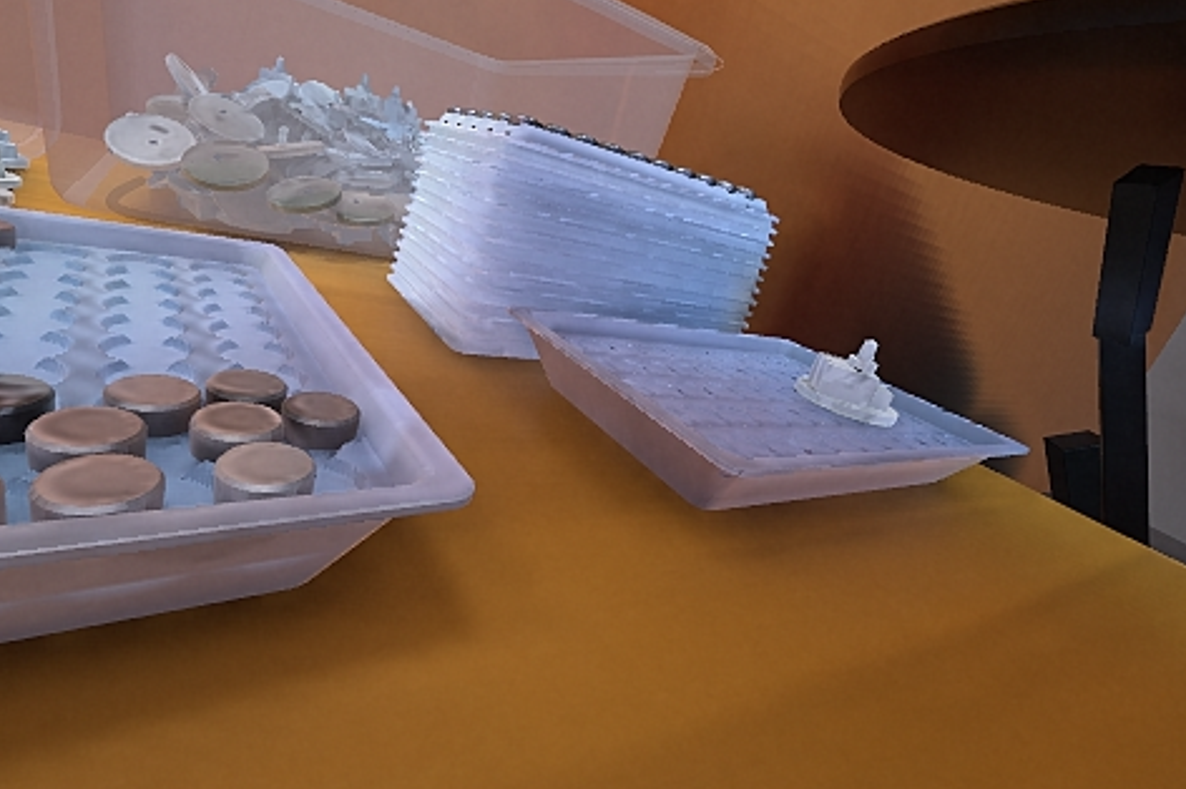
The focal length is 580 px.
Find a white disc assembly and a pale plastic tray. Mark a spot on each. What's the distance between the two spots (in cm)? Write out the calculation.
White disc assembly: at (827, 380), depth: about 18.6 cm
Pale plastic tray: at (742, 400), depth: about 17.4 cm
Difference across the image: about 3.2 cm
Depth difference = 18.6 - 17.4 = 1.2 cm
Distance = sqrt(difference across the image^2 + depth difference^2) = sqrt(3.2^2 + 1.2^2) = 3.4 cm
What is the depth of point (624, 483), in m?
0.14
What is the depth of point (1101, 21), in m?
0.28
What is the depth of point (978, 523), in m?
0.17
